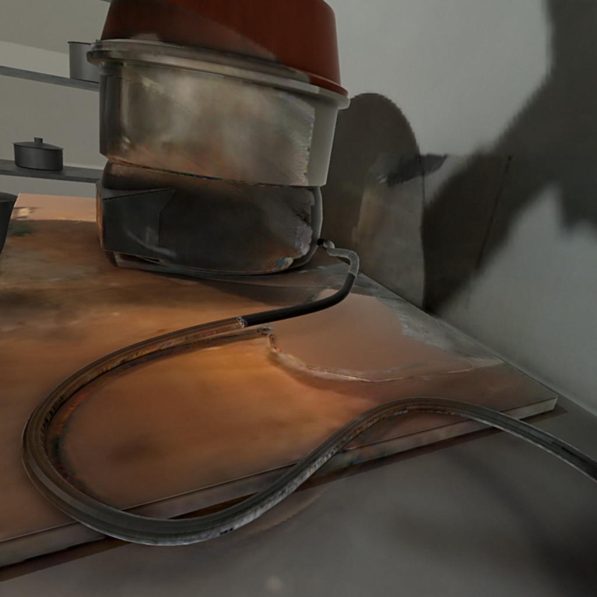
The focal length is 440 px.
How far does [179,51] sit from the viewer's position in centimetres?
39.2

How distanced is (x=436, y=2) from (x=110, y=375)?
0.50 meters

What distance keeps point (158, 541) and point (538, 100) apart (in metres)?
0.42

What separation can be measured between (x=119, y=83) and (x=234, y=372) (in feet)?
1.06

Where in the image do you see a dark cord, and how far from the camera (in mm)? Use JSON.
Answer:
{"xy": [150, 530], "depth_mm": 162}

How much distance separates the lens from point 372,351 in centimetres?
35.4

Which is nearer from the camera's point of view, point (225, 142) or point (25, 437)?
point (25, 437)

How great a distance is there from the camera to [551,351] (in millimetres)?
368

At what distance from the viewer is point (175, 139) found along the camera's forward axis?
42.5 centimetres

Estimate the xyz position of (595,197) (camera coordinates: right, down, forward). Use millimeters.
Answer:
(224, -76, 334)

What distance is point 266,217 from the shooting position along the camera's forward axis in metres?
0.46

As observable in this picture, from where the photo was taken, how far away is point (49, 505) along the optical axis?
0.17m

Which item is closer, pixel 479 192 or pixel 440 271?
pixel 479 192

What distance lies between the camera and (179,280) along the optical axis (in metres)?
0.45

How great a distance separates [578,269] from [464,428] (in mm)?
167

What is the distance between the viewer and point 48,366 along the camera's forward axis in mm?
266

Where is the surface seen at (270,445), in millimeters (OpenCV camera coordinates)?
(-14, 76, 228)

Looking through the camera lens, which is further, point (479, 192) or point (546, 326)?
point (479, 192)
